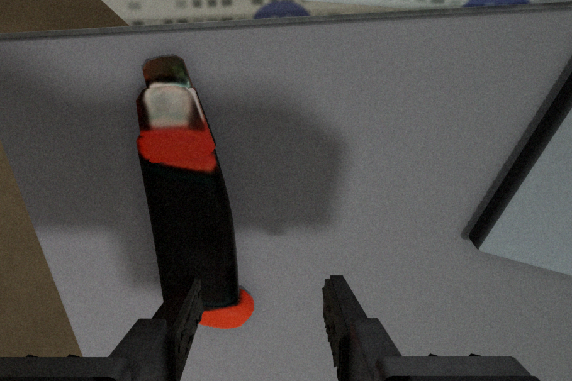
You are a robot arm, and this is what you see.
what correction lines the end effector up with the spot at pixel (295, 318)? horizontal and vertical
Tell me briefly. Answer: Roughly 1.5cm right and 4.7cm down.
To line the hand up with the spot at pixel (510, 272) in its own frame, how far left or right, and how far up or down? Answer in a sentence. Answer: The gripper should go 12.4cm right and 1.7cm down.
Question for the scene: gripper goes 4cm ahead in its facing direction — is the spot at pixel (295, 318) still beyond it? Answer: yes
